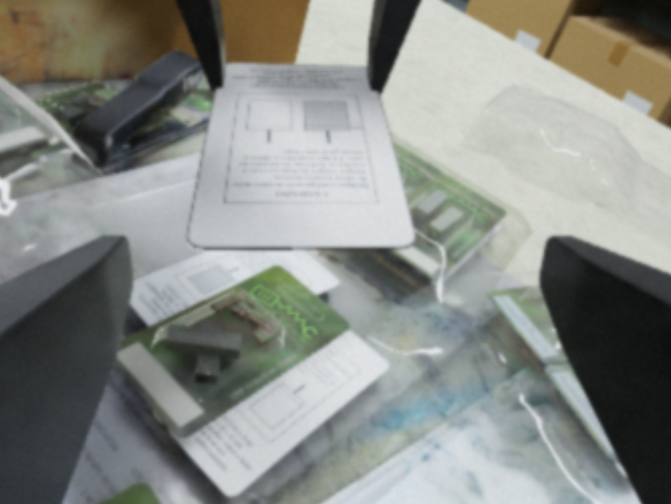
<question>How much farther away does the black stapler @ (115,121) sit than the point at (35,261)?</question>
<answer>6.6 cm more distance.</answer>
<question>how far the point at (164,440) from the black stapler @ (115,121)</question>
<answer>My estimate is 20.7 cm.</answer>
<question>Tell me how far into the scene the point at (210,31) sits, measured from the camera.</question>
<answer>It's 19.2 cm away.</answer>
<question>What is the depth value of the point at (39,359)?</question>
<answer>About 7.7 cm.</answer>
<question>What's nearer the camera in this picture, the point at (591,353) or the point at (283,77)?</question>
<answer>The point at (591,353) is the nearer one.</answer>
<question>distance the point at (333,81) and the point at (591,353)</question>
<answer>Around 14.3 cm, point to point.</answer>
